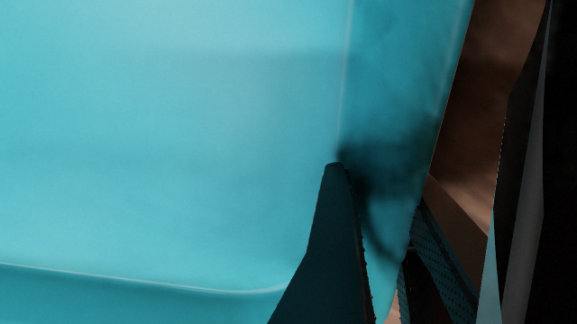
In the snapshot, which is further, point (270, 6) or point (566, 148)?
point (270, 6)

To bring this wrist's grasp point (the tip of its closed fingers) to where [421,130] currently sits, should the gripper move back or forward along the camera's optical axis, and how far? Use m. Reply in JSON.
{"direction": "back", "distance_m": 0.033}

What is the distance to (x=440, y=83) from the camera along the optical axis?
7.8 centimetres

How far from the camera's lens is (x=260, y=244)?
144 mm

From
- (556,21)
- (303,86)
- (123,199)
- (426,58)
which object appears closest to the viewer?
(556,21)

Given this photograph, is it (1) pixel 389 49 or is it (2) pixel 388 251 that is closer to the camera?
(1) pixel 389 49

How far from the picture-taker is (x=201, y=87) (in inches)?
4.28

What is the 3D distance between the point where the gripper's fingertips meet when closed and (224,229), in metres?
0.043

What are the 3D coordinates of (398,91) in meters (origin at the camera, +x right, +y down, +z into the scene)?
(0.018, -0.011, 0.087)

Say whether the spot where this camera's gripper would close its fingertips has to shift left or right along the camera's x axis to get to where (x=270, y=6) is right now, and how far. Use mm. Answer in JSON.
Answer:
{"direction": "left", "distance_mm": 21}

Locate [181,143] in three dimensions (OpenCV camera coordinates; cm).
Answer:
(-2.4, -0.4, 12.1)

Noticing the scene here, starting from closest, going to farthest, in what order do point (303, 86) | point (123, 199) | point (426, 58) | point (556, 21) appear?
point (556, 21), point (426, 58), point (303, 86), point (123, 199)

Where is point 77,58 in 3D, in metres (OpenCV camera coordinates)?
(-0.042, -0.021, 0.108)

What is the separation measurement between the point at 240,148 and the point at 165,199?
0.097 feet

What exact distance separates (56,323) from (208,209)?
0.072 m

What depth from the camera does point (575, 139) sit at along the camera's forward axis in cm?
1.7

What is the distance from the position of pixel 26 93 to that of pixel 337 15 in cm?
7.0

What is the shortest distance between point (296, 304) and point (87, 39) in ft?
0.218

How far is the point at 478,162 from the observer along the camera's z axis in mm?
116

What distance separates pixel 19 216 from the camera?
153 mm

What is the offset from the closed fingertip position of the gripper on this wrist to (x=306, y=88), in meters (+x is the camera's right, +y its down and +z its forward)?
(-0.014, -0.019, -0.015)

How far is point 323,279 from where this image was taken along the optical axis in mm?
77

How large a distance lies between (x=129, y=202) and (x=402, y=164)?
0.077 m

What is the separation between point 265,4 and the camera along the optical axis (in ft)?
0.305

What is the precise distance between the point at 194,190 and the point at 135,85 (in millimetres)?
32

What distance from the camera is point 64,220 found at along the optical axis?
151 millimetres

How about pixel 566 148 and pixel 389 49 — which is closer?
pixel 566 148
